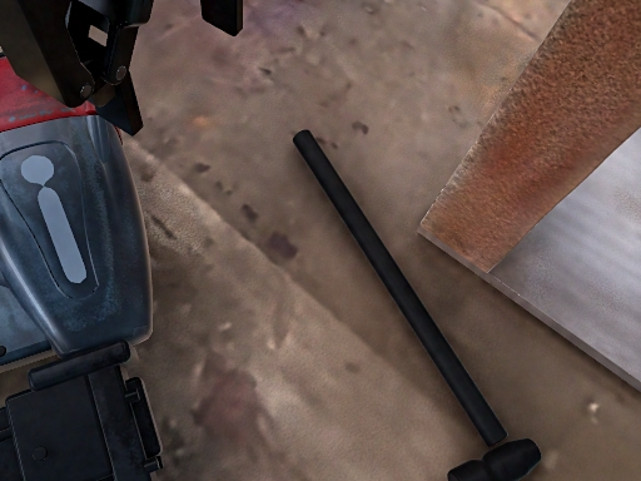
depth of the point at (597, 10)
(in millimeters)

217 mm

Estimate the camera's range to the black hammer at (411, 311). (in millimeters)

371 mm

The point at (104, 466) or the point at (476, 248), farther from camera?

the point at (476, 248)

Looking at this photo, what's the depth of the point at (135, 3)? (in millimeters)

213 mm

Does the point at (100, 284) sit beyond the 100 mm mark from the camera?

yep

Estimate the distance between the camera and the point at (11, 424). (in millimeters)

297 mm

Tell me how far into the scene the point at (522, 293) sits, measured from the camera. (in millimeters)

389 mm

